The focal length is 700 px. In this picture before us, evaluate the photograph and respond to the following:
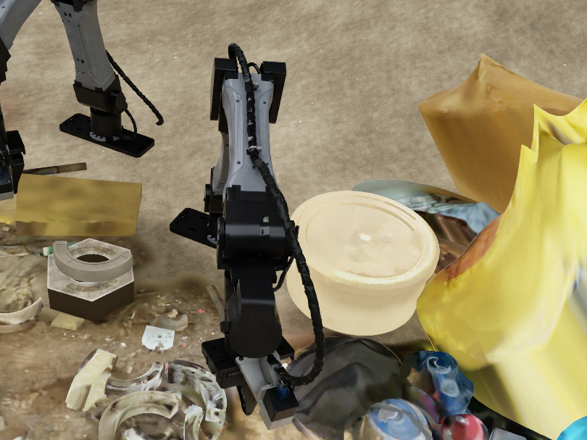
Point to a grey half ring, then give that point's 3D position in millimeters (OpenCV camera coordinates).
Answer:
(105, 274), at (-293, 85, 1085)

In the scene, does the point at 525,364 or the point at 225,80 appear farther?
the point at 525,364

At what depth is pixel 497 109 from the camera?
1.146m

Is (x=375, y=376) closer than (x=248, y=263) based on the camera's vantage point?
No

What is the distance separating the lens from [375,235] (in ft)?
3.830

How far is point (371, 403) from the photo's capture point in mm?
985

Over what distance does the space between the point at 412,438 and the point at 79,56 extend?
0.901 meters

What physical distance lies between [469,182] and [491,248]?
294 millimetres

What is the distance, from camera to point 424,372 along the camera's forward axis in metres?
1.012

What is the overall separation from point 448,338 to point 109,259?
0.557m

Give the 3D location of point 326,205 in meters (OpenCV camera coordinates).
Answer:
(0.057, -0.025, 1.209)

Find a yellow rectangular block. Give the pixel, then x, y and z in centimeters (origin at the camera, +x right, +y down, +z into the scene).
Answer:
(54, 196), at (-43.5, -4.3, 126.9)

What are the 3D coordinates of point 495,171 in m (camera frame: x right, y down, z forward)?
(0.368, -0.088, 1.265)

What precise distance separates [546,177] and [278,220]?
0.390 meters

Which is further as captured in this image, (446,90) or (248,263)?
(446,90)

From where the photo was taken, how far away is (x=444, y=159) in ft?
4.537

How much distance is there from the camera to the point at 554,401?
97.4cm

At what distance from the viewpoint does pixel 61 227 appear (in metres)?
1.221

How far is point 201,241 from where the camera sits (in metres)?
1.256
